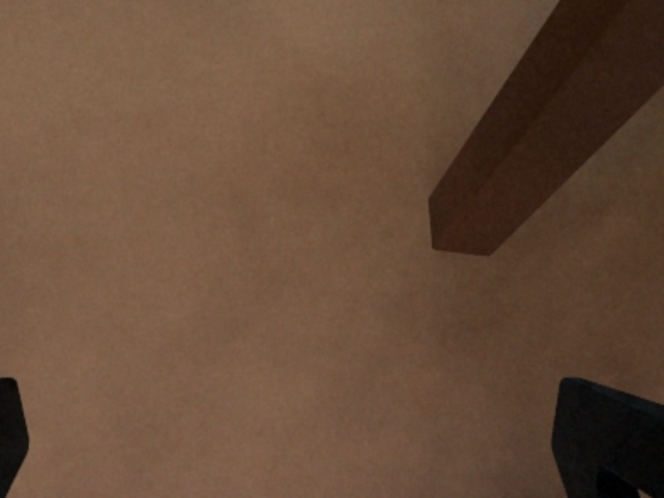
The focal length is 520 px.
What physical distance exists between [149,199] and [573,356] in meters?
0.40

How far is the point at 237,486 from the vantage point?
36.2 centimetres

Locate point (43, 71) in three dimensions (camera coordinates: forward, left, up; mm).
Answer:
(493, 274, 168)

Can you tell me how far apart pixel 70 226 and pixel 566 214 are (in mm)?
479

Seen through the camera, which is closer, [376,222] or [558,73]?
[558,73]

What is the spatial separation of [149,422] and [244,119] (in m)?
0.29

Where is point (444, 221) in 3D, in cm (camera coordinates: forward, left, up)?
(46.6, -10.1, 2.5)

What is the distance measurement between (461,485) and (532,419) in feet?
0.28

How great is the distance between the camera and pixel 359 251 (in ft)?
1.55

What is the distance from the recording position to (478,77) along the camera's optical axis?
24.66 inches

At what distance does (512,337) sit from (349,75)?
32.9cm

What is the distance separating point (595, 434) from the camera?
0.242 ft

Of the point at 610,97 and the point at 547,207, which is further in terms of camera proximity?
the point at 547,207

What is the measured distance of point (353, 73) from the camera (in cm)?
58.2

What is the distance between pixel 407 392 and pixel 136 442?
0.670 ft

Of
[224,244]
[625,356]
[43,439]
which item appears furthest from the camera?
[625,356]

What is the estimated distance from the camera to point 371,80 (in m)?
0.58

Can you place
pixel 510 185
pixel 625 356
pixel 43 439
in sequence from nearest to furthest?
pixel 43 439 → pixel 510 185 → pixel 625 356

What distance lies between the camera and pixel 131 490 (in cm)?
34.8

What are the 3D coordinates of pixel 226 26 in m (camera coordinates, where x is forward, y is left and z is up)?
(0.575, 0.118, 0.248)

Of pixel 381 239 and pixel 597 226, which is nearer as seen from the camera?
pixel 381 239

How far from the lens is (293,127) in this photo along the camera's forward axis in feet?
1.73

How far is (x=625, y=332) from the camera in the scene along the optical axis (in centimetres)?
49.3
